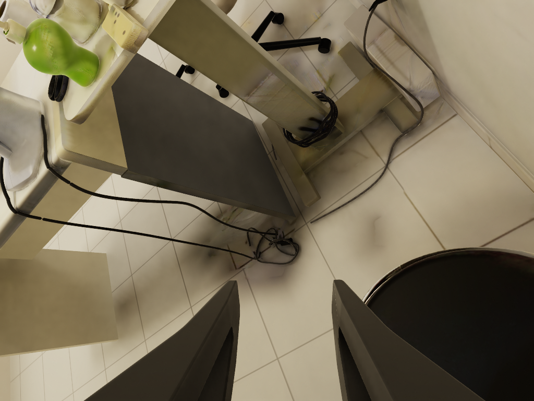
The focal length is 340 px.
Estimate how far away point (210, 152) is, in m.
1.06
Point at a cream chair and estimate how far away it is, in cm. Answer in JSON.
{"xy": [322, 47], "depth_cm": 129.5}
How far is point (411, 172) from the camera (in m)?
1.05
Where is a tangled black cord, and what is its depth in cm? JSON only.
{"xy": [283, 243], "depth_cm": 126.1}
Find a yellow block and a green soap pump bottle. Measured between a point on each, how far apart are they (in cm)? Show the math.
Yellow block: pixel (124, 37), depth: about 49.8 cm
Green soap pump bottle: pixel (62, 55), depth: about 53.2 cm
Offset across the image: about 11.2 cm
Depth offset = 53.2 - 49.8 = 3.4 cm
Total distance = sqrt(offset across the image^2 + depth offset^2) = sqrt(11.2^2 + 3.4^2) = 11.7 cm
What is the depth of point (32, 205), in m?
0.72
